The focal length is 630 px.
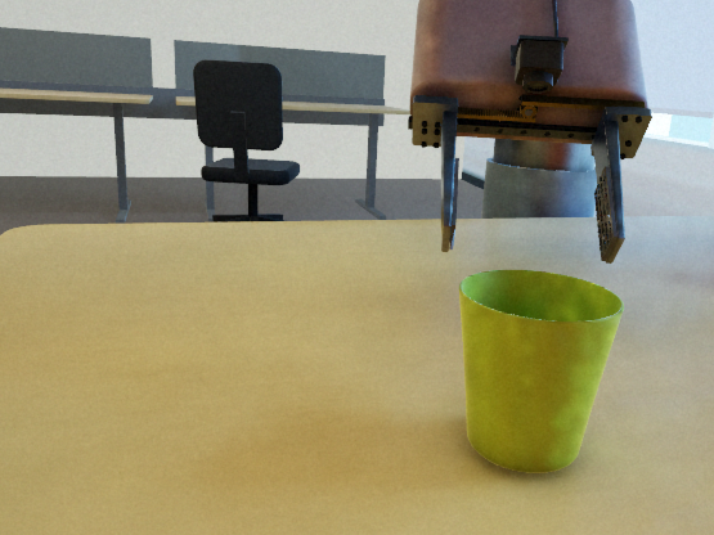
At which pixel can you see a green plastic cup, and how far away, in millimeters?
(555, 326), 256 millimeters

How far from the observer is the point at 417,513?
263mm

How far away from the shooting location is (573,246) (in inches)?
28.36

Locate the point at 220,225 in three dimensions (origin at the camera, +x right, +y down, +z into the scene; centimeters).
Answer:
(-15.8, -4.9, 74.8)

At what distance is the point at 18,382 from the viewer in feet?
1.199

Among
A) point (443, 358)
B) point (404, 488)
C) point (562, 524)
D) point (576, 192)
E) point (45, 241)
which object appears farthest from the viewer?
point (576, 192)

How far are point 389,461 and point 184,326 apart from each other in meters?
0.210

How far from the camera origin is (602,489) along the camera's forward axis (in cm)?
28.1

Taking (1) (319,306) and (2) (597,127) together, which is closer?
(2) (597,127)

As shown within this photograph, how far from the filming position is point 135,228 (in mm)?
720

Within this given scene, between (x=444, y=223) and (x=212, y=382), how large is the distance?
161 millimetres

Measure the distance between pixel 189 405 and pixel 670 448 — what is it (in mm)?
251

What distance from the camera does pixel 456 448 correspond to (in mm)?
310

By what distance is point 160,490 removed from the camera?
0.276 m

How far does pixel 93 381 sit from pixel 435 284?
0.295 m

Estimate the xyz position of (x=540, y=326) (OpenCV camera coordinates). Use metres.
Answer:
(0.076, 0.024, 0.257)

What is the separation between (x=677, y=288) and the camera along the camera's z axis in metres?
0.576

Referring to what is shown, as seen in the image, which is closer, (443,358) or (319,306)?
(443,358)
